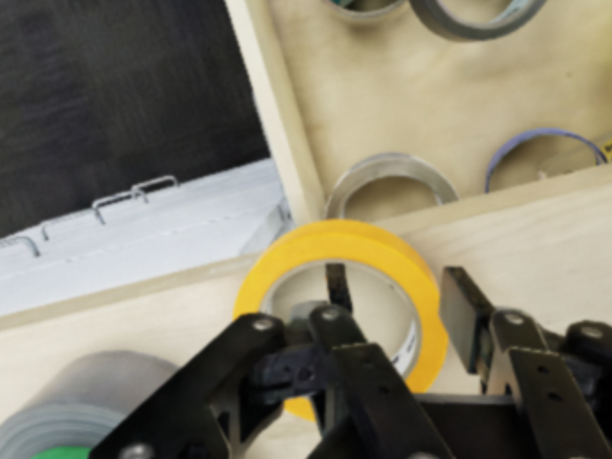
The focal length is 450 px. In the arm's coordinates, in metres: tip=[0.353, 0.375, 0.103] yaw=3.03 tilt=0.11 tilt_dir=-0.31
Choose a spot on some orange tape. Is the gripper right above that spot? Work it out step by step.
Orange tape: pixel (296, 251)
Where the gripper would land: (389, 254)
Error right in the picture ~ -0.043 m
Error up in the picture ~ -0.002 m
Picture right, in the arm's axes = (cos(yaw), sin(yaw)) = (cos(3.03), sin(3.03)) = (-0.994, 0.111)
Picture up, in the arm's axes = (-sin(yaw), cos(yaw)) = (-0.111, -0.994)
Move = error right * picture right + error up * picture up = -0.043 * (-0.994, 0.111) + (-0.002) * (-0.111, -0.994) = (0.043, -0.003) m
New position = tip + move = (0.353, 0.375) + (0.043, -0.003) = (0.396, 0.372) m
Length of the move = sqrt(0.043**2 + (-0.003)**2) = 0.043 m
Lined up (within 0.02 m)? 0.043 >= 0.02, so no
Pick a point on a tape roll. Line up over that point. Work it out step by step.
Tape roll: pixel (399, 166)
Where the gripper would land: (389, 254)
Error right in the picture ~ 0.012 m
Error up in the picture ~ 0.020 m
Picture right, in the arm's axes = (cos(yaw), sin(yaw)) = (cos(3.03), sin(3.03)) = (-0.994, 0.111)
Picture up, in the arm's axes = (-sin(yaw), cos(yaw)) = (-0.111, -0.994)
Move = error right * picture right + error up * picture up = 0.012 * (-0.994, 0.111) + 0.020 * (-0.111, -0.994) = (-0.014, -0.019) m
New position = tip + move = (0.353, 0.375) + (-0.014, -0.019) = (0.339, 0.356) m
Length of the move = sqrt((-0.014)**2 + (-0.019)**2) = 0.024 m
Lined up before moving (within 0.02 m)? 0.024 >= 0.02, so no
